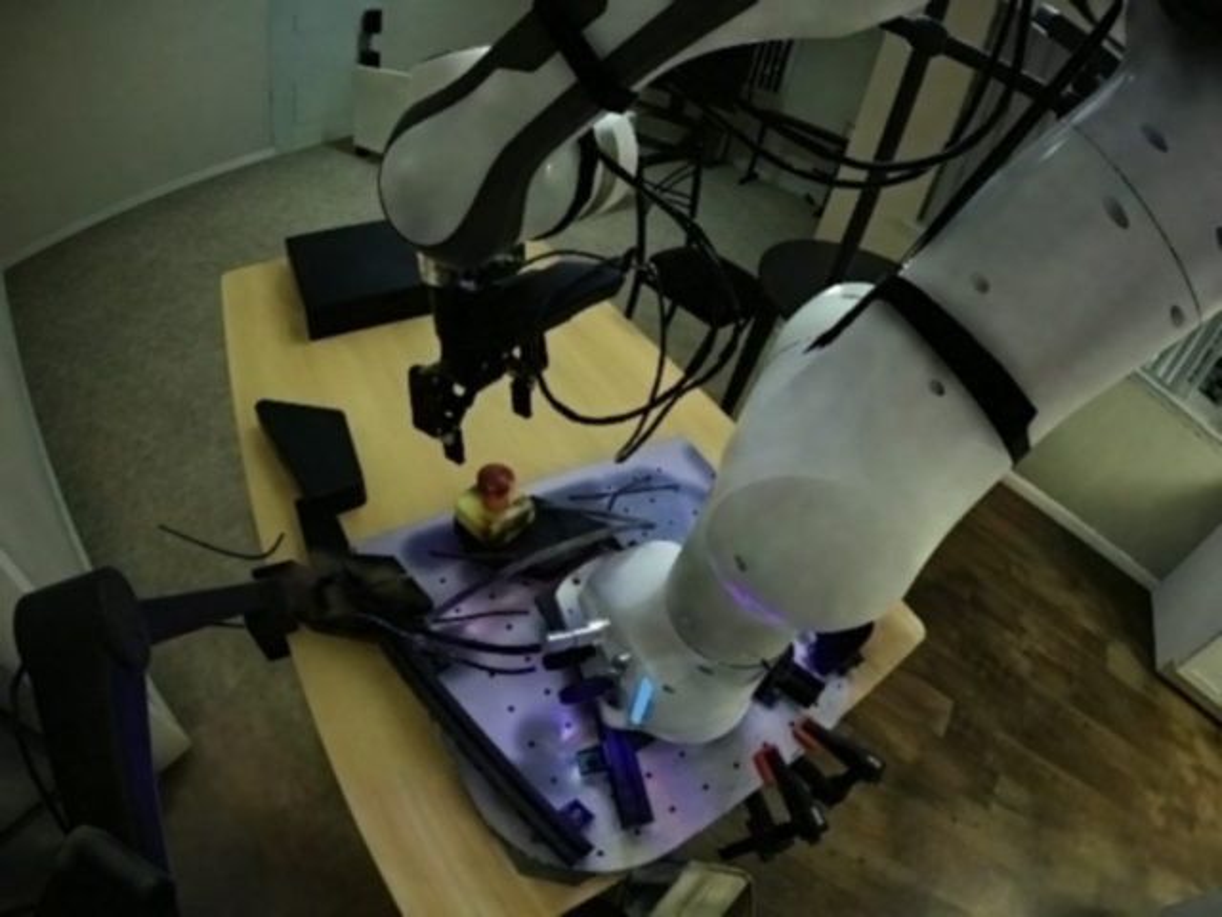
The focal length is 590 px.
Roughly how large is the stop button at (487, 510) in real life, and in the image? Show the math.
True span ≈ 8.7 cm
Edges: (456, 534), (517, 488)
Apparent span = sqrt((517 - 456)^2 + (534 - 488)^2) = 76 px
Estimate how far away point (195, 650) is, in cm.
129.3
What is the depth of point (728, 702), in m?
0.456
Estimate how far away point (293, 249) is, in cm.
93.8
